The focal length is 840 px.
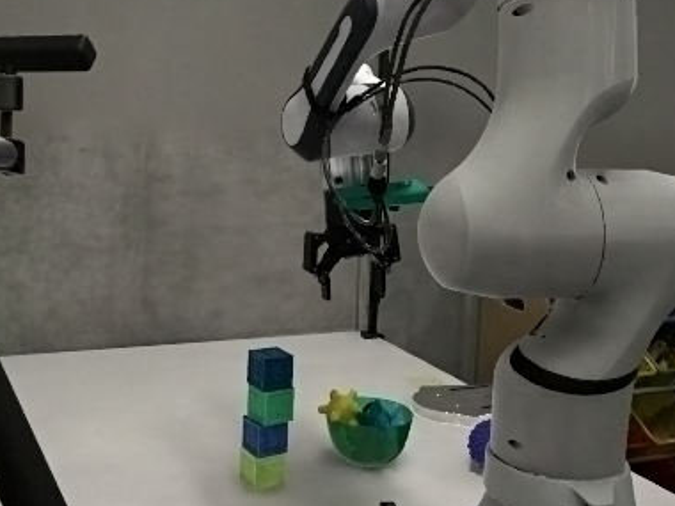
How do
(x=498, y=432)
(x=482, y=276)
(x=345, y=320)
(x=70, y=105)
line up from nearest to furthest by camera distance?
1. (x=482, y=276)
2. (x=498, y=432)
3. (x=70, y=105)
4. (x=345, y=320)

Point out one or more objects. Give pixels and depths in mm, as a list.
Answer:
- green bowl (368,442): 1408 mm

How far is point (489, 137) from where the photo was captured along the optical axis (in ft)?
2.312

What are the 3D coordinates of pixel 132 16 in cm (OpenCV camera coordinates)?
(-49.3, -56.8, 194.0)

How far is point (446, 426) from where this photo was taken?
166.0 centimetres

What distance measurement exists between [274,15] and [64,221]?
29.08 inches

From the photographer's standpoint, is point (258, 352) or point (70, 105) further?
point (70, 105)

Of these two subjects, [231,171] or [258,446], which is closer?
[258,446]

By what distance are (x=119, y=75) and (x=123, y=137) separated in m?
0.150

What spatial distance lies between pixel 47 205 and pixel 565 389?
1524 mm

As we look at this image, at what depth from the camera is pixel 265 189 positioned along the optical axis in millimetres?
2159

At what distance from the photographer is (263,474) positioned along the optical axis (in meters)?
1.334

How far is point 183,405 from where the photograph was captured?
1.688 meters

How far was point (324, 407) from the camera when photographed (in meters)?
1.446

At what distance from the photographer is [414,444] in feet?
5.126

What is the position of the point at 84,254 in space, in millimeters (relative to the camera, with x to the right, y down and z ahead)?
(-617, 5, 1986)

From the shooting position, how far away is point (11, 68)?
80.8 cm

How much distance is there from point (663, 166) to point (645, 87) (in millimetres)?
273
